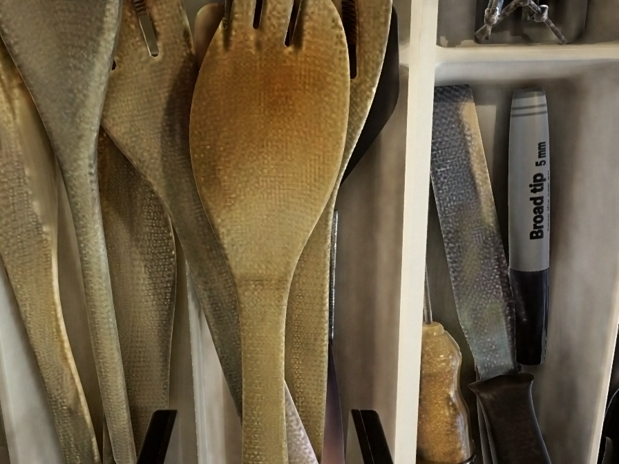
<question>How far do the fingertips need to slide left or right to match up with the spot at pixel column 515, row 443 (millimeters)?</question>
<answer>122 right</answer>
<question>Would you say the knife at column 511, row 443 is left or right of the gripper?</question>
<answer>right</answer>
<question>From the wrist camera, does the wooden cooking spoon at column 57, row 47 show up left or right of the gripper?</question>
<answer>left</answer>
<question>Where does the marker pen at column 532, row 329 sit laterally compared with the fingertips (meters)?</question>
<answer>0.136 right</answer>
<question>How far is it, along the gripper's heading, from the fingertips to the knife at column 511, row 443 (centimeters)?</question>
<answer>9.4</answer>
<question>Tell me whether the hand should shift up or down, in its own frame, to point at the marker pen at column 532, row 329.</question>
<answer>down</answer>
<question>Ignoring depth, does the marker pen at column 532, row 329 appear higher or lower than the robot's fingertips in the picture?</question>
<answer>higher</answer>
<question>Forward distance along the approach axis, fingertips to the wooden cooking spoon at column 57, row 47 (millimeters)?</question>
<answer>97</answer>
